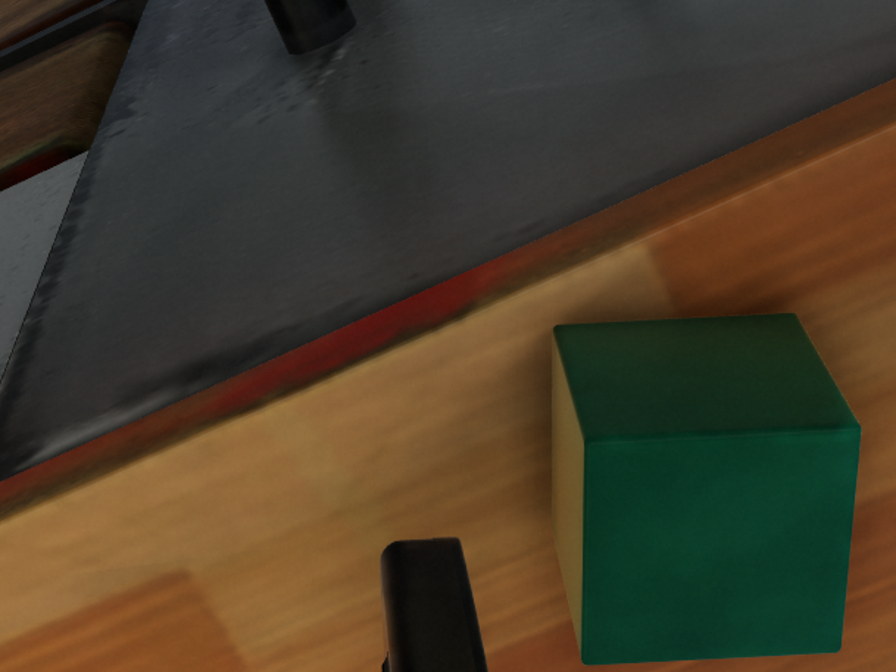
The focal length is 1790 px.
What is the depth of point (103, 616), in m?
0.232
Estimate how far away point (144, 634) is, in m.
0.233
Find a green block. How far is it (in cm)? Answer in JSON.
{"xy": [652, 465], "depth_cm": 18.9}
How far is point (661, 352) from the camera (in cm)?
20.5
